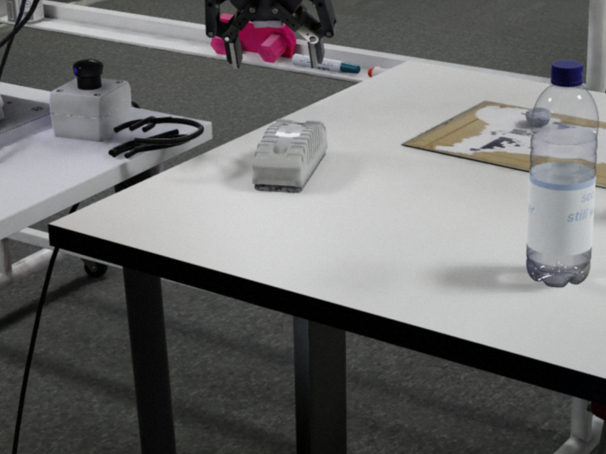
Input: Along the viewing direction, how far away is the water bottle located at (577,125)? (Unit: cm) A rough figure will do.
Output: 141 centimetres
Input: Of the point at (45,365) and the brown board located at (479,127), which is a longer way from the camera?
Output: the point at (45,365)
Input: What depth does the camera see the grey whiteboard eraser located at (276,159) at? (Unit: cm) A rough figure will do.
Output: 173 centimetres
Input: Which has the lower depth value, the point at (556,224) or the emergency stop box located at (96,113)?
Output: the point at (556,224)
Input: Check whether the point at (560,246) lies at a greater depth than the point at (4,145). Reply YES or NO.
Output: NO
